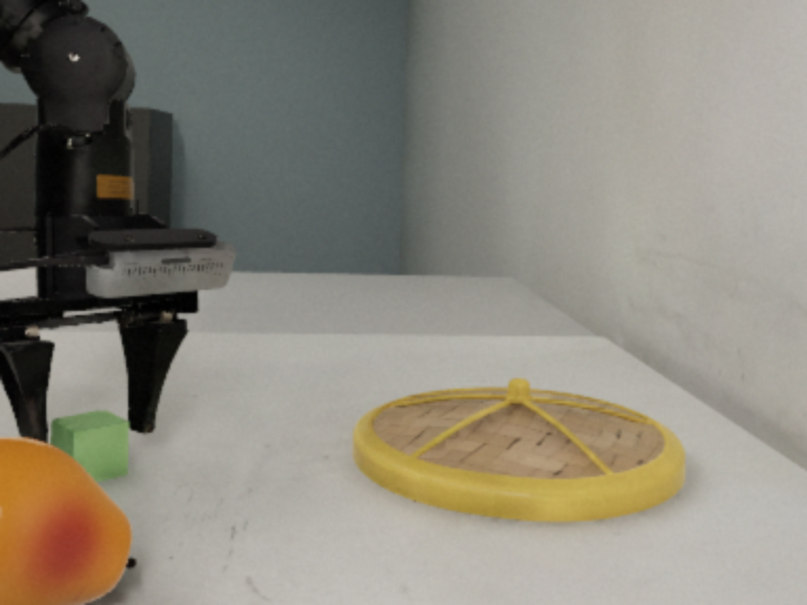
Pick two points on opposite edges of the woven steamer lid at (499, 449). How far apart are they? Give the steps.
Physical span ~ 21.5 cm
Endpoints: (353, 449), (685, 449)
Span in pixels = 685 - 353 = 332 px
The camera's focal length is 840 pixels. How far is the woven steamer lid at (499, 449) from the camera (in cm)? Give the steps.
Distance from the camera = focal length * physical span / span in pixels = 840 * 21.5 / 332 = 54.4 cm
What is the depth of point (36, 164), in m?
0.507
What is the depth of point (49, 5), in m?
0.507
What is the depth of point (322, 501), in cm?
49.0
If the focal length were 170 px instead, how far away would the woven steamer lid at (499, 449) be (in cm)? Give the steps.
Distance from the camera = focal length * physical span / span in pixels = 170 * 21.5 / 332 = 11.0 cm
